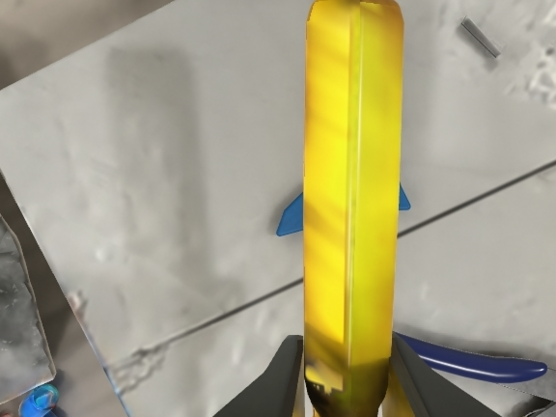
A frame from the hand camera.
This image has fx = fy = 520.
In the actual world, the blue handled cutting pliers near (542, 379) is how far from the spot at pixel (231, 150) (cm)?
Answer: 15.4 centimetres
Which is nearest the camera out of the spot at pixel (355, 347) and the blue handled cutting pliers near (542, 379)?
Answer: the spot at pixel (355, 347)
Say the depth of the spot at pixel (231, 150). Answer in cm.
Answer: 21.3 centimetres
